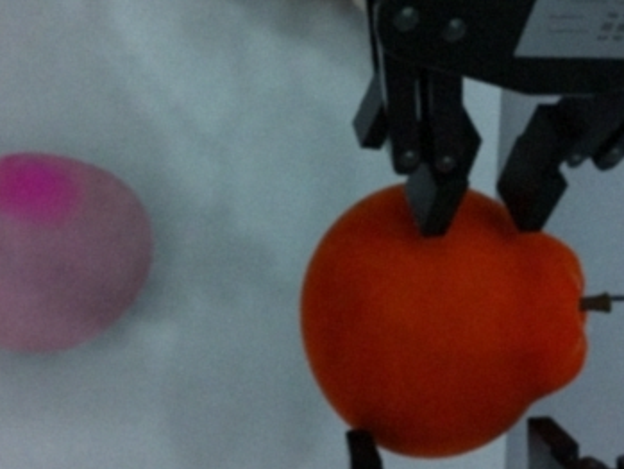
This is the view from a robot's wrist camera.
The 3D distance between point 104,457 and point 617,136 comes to 21 cm.
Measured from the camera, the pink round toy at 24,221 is 19 cm away.
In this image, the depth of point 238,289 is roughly 29 cm.
